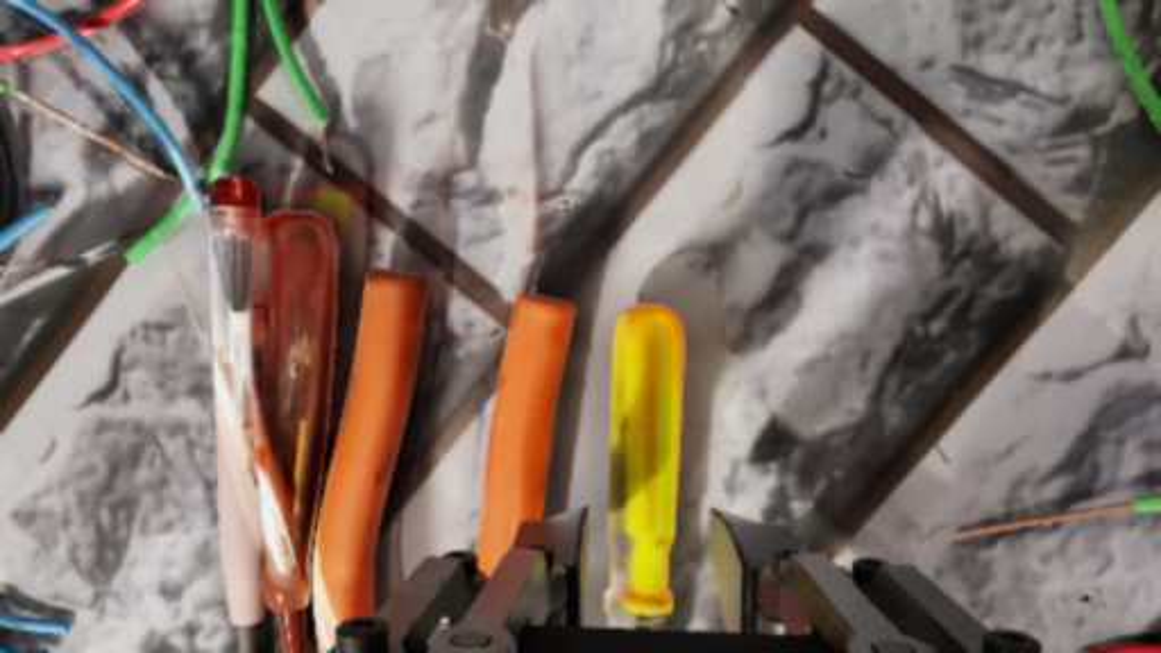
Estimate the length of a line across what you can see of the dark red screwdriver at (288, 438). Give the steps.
Real size: about 10.8 cm
Edges: (282, 643), (296, 211)
Size in pixels = sqrt((296 - 282)^2 + (643 - 211)^2) = 432 px
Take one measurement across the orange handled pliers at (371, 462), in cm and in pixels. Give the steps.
Real size: about 1.4 cm
Edges: (333, 456), (394, 467)
Size in pixels = sqrt((394 - 333)^2 + (467 - 456)^2) = 62 px
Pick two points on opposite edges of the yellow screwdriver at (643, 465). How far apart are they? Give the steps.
Real size: about 1.6 cm
Edges: (610, 465), (677, 467)
Size in pixels = sqrt((677 - 610)^2 + (467 - 465)^2) = 67 px
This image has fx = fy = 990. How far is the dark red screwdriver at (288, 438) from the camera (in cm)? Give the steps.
Depth = focal length * real size / size in pixels = 990 * 10.8 / 432 = 24.8 cm
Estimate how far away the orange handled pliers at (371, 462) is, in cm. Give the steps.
Depth = focal length * real size / size in pixels = 990 * 1.4 / 62 = 22.4 cm
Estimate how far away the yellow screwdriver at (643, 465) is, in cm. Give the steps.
Depth = focal length * real size / size in pixels = 990 * 1.6 / 67 = 23.6 cm
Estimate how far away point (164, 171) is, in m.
0.242
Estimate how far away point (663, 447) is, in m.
0.229
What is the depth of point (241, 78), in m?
0.237
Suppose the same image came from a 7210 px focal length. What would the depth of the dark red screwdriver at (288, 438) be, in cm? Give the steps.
Depth = focal length * real size / size in pixels = 7210 * 10.8 / 432 = 180.2 cm
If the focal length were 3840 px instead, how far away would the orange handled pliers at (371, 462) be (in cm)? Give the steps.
Depth = focal length * real size / size in pixels = 3840 * 1.4 / 62 = 86.7 cm
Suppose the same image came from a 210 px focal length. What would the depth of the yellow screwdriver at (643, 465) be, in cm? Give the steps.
Depth = focal length * real size / size in pixels = 210 * 1.6 / 67 = 5.0 cm
